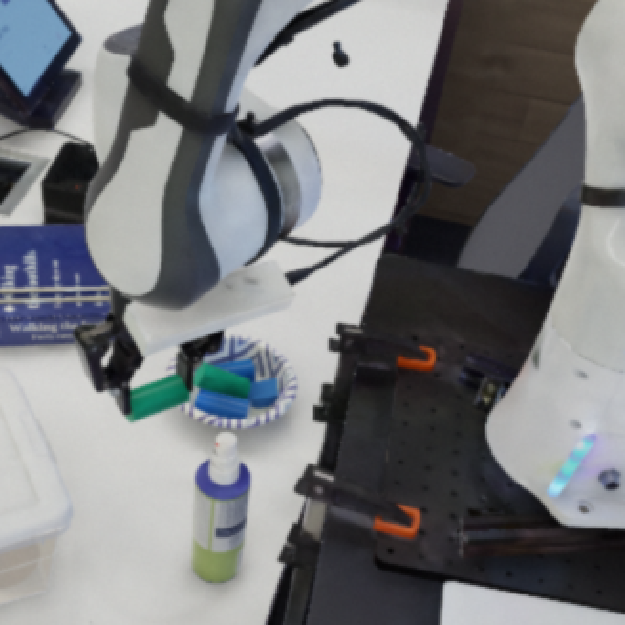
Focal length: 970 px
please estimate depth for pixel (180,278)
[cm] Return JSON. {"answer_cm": 60.4}
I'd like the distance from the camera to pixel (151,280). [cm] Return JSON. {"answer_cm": 60.5}
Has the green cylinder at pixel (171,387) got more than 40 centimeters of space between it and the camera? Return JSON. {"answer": true}
